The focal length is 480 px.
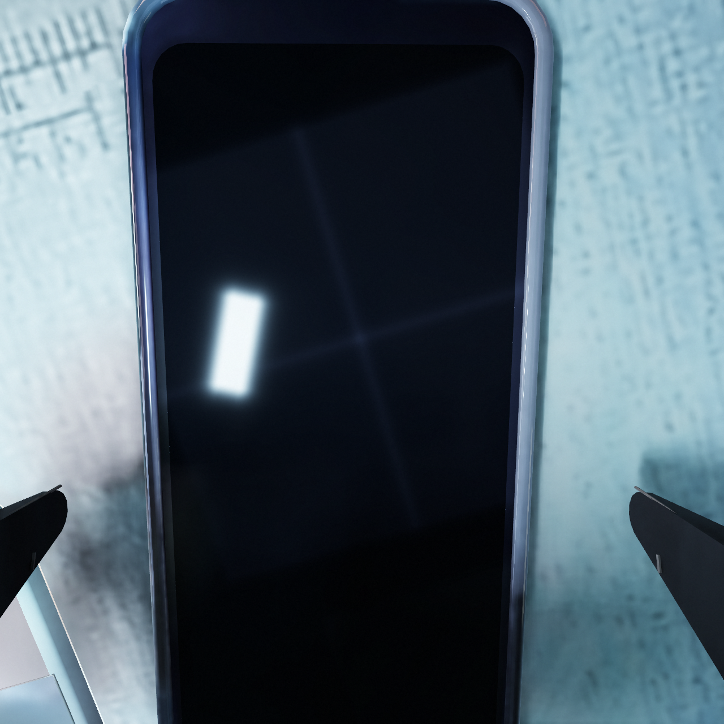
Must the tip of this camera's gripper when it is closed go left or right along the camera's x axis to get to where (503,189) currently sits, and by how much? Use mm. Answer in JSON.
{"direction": "right", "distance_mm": 30}

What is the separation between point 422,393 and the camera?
9.6 centimetres

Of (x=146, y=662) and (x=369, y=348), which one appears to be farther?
(x=146, y=662)

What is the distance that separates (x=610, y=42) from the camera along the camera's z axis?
0.321ft

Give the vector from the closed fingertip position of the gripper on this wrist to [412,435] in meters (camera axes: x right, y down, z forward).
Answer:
(0.013, -0.005, 0.004)

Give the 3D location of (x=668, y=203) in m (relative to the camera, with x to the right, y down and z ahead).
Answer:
(0.065, -0.033, 0.102)

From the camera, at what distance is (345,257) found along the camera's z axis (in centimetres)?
9.2

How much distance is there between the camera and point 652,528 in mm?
76

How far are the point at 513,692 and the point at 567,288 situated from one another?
0.087 meters

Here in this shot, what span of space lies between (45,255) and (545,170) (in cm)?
10.3

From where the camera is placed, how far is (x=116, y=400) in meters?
0.107

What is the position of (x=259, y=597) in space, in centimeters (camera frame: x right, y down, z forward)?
(-2.1, 4.9, 10.1)

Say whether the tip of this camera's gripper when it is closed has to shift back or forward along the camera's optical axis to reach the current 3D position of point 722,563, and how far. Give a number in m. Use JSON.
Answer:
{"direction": "back", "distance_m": 0.031}

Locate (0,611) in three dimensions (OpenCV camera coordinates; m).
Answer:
(-0.051, 0.035, 0.068)

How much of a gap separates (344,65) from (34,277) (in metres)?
0.078

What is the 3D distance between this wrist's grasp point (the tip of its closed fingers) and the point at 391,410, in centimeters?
1.4

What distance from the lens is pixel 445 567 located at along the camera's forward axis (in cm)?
10.0

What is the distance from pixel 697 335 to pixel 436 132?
71 millimetres

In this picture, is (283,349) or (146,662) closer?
(283,349)

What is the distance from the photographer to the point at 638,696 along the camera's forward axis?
4.57 inches

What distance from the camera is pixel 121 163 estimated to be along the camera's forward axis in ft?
0.330

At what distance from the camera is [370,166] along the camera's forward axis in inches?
3.55

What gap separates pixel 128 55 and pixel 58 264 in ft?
0.146

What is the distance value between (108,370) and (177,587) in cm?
4.9
